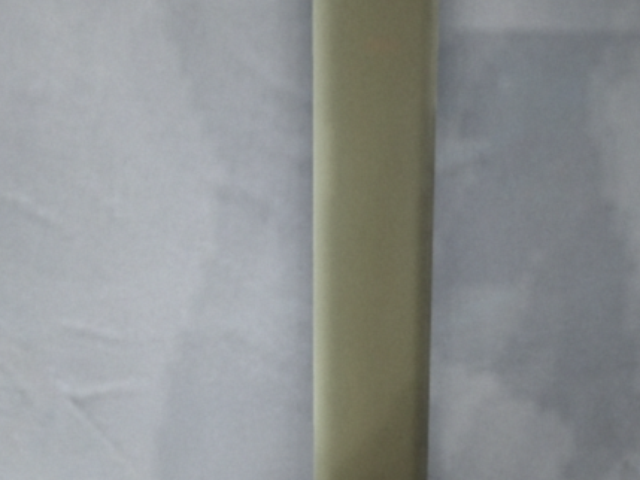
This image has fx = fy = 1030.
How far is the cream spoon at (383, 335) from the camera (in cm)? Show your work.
Physical size: about 1.0 cm
Edges: (313, 335), (431, 335)
Size in pixels = 431 - 313 = 118 px
Depth = focal length * physical size / size in pixels = 1030 * 1.0 / 118 = 8.7 cm
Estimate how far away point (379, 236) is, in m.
0.09
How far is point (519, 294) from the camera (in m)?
0.12
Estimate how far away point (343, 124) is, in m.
0.08
